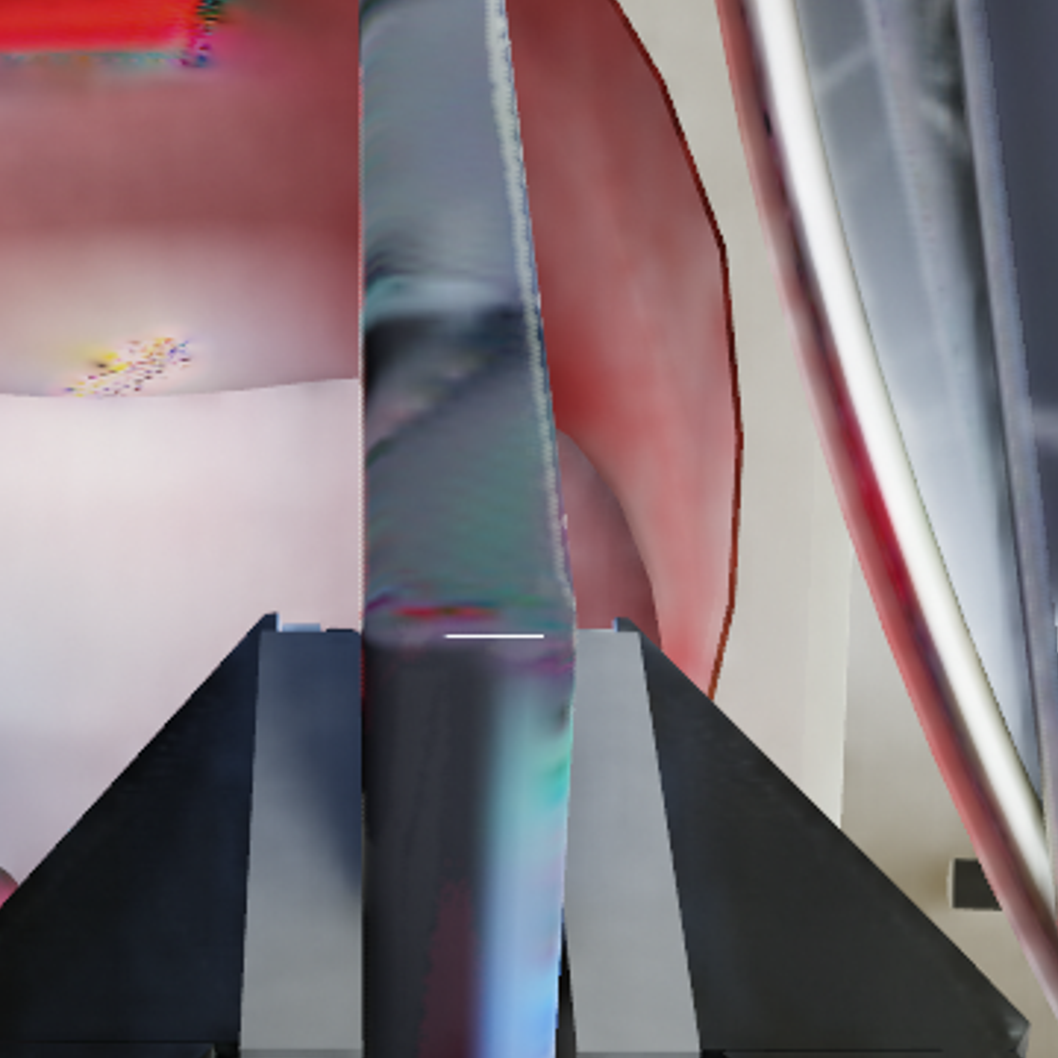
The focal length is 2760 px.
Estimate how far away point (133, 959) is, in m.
0.141
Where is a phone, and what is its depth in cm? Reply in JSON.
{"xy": [430, 265], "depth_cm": 16.1}
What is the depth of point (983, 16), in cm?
29.8
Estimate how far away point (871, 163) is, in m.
0.307
